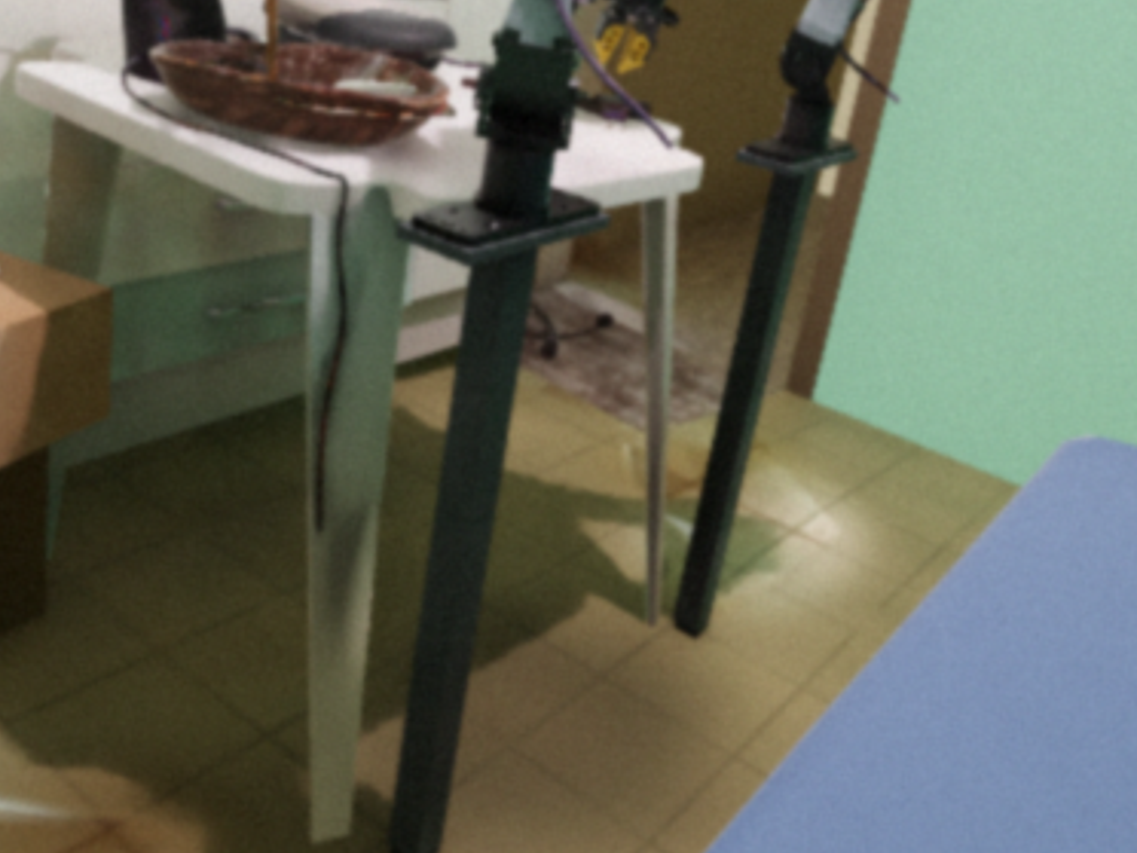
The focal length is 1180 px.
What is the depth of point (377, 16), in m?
1.599
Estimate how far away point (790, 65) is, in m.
1.485
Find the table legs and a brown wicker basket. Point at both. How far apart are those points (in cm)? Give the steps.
Table legs: at (337, 720), depth ≈ 125.7 cm
Brown wicker basket: at (215, 90), depth ≈ 122.1 cm
Difference across the image ≈ 67.7 cm
Depth difference = 125.7 - 122.1 = 3.6 cm
Distance = sqrt(difference across the image^2 + depth difference^2) = sqrt(67.7^2 + 3.6^2) = 67.8 cm
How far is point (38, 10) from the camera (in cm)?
153.5
